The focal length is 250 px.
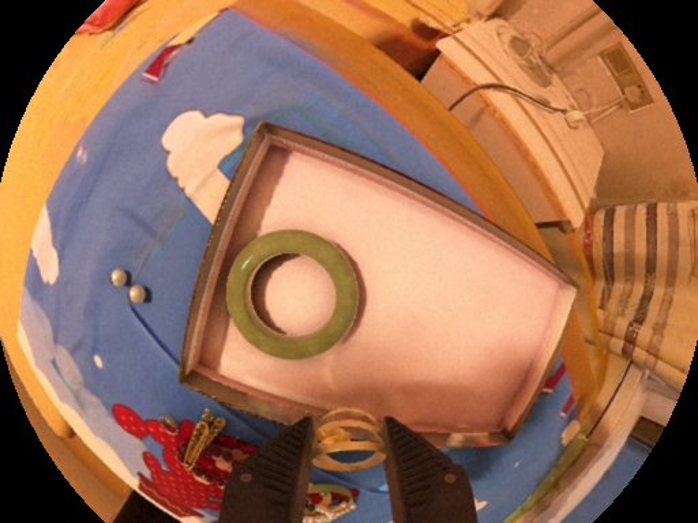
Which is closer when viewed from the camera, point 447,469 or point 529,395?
point 447,469

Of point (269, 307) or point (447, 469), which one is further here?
point (269, 307)

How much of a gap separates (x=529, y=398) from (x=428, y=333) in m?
0.146

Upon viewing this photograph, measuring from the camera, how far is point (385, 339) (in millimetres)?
167

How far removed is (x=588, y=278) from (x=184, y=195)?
0.817 metres

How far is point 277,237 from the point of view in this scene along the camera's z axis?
0.138 meters

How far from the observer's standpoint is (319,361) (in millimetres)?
161

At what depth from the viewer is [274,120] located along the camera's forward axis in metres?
0.150

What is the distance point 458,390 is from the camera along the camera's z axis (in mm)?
179

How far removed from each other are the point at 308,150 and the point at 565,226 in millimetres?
697

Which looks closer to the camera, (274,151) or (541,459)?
(274,151)

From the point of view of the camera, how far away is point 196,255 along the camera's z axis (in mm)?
148

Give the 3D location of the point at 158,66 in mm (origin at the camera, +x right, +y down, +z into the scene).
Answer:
(-181, -186, 129)

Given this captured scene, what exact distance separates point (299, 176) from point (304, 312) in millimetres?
90

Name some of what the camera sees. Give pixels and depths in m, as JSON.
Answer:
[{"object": "gold pin brooch", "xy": [210, 437], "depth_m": 0.148}, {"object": "green jade bangle", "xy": [315, 247], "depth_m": 0.140}]

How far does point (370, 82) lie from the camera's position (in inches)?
6.24

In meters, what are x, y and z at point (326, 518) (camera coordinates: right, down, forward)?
(-0.022, 0.257, 0.149)

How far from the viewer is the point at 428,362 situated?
0.173 m
